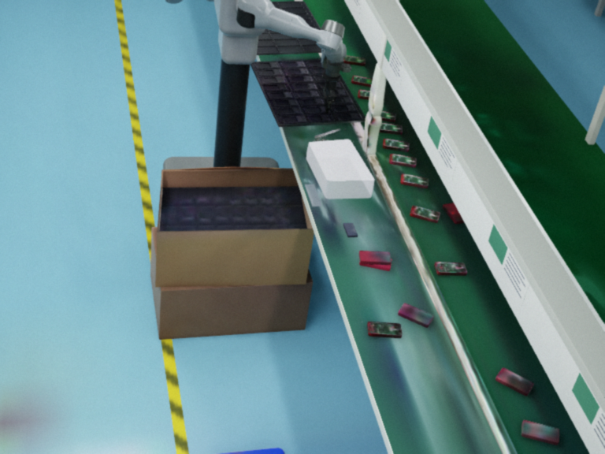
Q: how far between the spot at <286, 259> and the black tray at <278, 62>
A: ~117 cm
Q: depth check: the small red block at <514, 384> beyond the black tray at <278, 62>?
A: No
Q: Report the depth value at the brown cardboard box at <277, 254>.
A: ~399 cm
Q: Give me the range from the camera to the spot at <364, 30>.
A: ~416 cm
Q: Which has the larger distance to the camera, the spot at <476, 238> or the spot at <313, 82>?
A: The spot at <313, 82>
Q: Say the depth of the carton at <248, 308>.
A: ~416 cm
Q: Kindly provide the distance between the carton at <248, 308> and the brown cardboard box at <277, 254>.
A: ~32 cm
